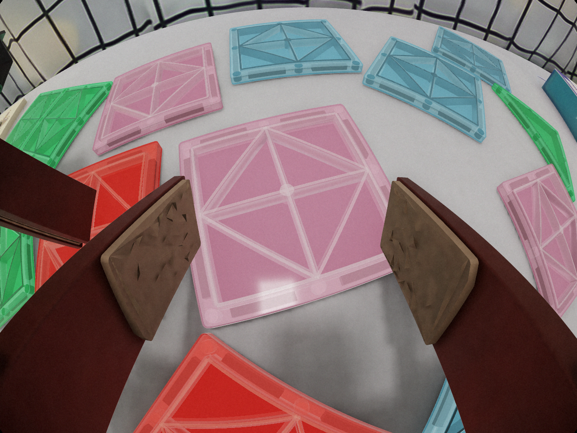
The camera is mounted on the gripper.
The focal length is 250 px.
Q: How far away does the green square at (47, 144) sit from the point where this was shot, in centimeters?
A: 10.5
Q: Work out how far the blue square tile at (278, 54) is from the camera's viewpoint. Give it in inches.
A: 4.8
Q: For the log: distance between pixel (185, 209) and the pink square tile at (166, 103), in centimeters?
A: 7.8
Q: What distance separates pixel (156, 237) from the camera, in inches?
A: 1.9
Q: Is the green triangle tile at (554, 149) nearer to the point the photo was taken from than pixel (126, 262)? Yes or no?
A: No
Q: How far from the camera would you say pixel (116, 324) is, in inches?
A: 1.3
